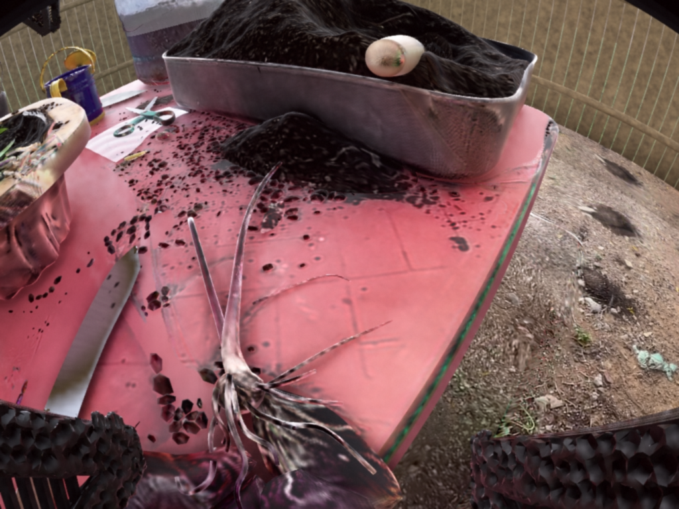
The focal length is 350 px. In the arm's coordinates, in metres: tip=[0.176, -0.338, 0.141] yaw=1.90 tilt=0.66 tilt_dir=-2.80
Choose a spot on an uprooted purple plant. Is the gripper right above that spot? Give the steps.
Uprooted purple plant: pixel (351, 470)
Where the gripper would land: (312, 491)
Gap right in the picture ≈ 0.015 m
Gap up in the picture ≈ 0.011 m
Picture right, in the arm's axes = (cos(yaw), sin(yaw)) = (cos(1.90), sin(1.90)) = (-0.323, 0.946)
Picture up, in the arm's axes = (-sin(yaw), cos(yaw)) = (-0.946, -0.323)
Move = gap right * picture right + gap up * picture up = 0.015 * (-0.323, 0.946) + 0.011 * (-0.946, -0.323) = (-0.015, 0.011) m
Goal = tip + move = (0.176, -0.338) + (-0.015, 0.011) = (0.161, -0.327) m
Length of the move = sqrt((-0.015)^2 + 0.011^2) = 0.019 m
Lined up (within 0.02 m)? 0.019 < 0.02, so yes
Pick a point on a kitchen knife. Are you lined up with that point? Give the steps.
Kitchen knife: pixel (77, 357)
Where the gripper would land: (312, 491)
Gap right in the picture ≈ -0.150 m
Gap up in the picture ≈ 0.056 m
Picture right, in the arm's axes = (cos(yaw), sin(yaw)) = (cos(1.90), sin(1.90)) = (-0.323, 0.946)
Picture up, in the arm's axes = (-sin(yaw), cos(yaw)) = (-0.946, -0.323)
Move = gap right * picture right + gap up * picture up = -0.150 * (-0.323, 0.946) + 0.056 * (-0.946, -0.323) = (-0.005, -0.160) m
Goal = tip + move = (0.176, -0.338) + (-0.005, -0.160) = (0.171, -0.498) m
Length of the move = sqrt((-0.005)^2 + (-0.160)^2) = 0.160 m
Lined up (within 0.02 m)? 0.160 >= 0.02, so no
